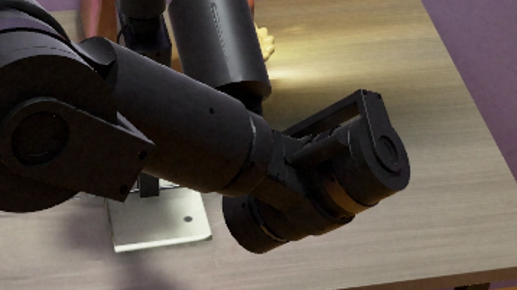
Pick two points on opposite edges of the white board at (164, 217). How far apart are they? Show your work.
Physical size ≈ 10.9 cm
Opposite edges: (109, 224), (206, 212)
Apparent size = √((206 - 109)² + (224 - 212)²) = 98 px
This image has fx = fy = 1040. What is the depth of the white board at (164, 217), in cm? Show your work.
Distance = focal length × physical size / apparent size = 1040 × 10.9 / 98 = 115.7 cm
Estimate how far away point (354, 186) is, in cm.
78.9
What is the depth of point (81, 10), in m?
1.455
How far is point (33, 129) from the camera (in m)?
0.498
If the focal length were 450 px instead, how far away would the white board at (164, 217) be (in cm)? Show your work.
Distance = focal length × physical size / apparent size = 450 × 10.9 / 98 = 50.1 cm
